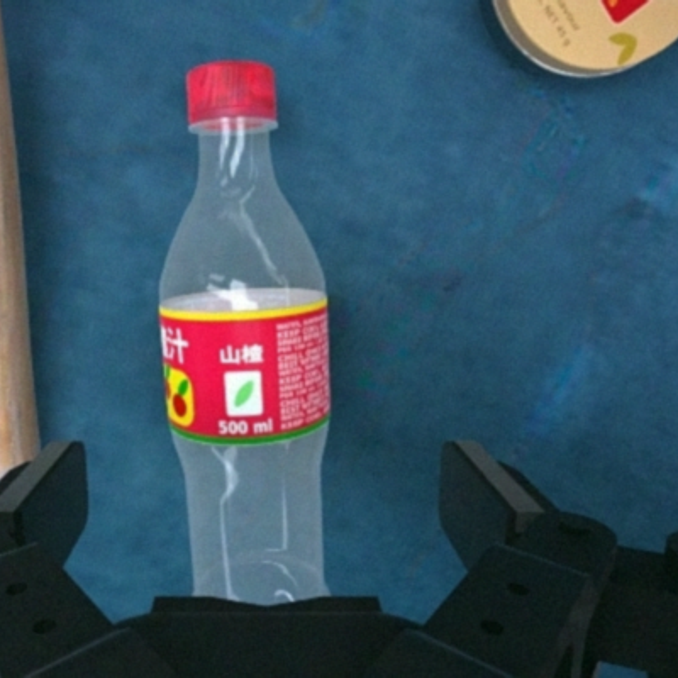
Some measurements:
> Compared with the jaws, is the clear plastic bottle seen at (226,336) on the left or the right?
left
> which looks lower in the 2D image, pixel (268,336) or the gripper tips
the gripper tips
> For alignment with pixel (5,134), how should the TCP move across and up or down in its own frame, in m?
left: 0.091 meters and up: 0.091 meters
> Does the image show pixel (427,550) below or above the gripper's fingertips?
below
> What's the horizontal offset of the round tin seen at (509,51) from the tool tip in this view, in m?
right: 0.095 meters
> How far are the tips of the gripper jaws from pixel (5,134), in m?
0.153 meters
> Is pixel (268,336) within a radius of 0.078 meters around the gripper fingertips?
yes
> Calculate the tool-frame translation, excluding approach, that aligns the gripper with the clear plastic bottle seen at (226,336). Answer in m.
left: 0.012 meters and up: 0.023 meters
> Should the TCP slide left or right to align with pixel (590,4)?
right
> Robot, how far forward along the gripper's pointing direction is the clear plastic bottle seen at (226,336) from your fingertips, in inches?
2.0 inches
